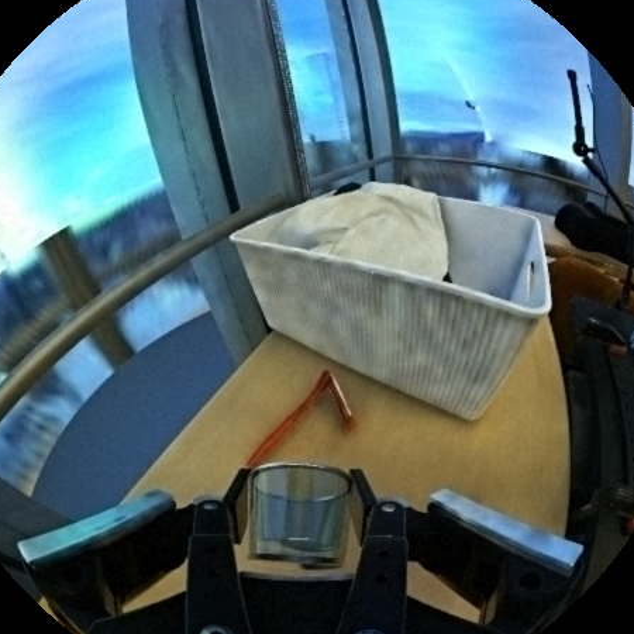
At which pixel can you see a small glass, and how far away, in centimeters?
(303,519), 7.7 centimeters

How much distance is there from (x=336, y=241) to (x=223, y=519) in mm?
331

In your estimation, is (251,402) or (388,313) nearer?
(388,313)

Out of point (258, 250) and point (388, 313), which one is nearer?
point (388, 313)

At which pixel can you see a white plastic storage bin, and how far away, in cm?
(296,286), 31.4 cm

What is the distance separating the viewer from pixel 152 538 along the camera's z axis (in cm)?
5.7

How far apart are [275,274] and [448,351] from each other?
21.7cm

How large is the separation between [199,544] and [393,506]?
2.45 inches

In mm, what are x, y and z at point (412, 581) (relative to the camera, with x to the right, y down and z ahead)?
(85, 224, 140)

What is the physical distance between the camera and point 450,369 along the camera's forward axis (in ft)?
0.76

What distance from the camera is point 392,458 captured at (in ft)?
0.80

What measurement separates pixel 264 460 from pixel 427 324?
21.6 centimetres

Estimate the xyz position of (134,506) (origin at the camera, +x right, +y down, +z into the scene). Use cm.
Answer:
(-5.6, 5.9, 5.5)

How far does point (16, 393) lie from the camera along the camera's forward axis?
5.67 inches

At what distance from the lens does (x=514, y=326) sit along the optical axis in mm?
162

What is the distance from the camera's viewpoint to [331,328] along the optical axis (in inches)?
12.55

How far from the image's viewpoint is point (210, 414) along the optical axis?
0.31 metres

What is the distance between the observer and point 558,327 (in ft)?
1.92

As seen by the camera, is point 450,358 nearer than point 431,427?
Yes
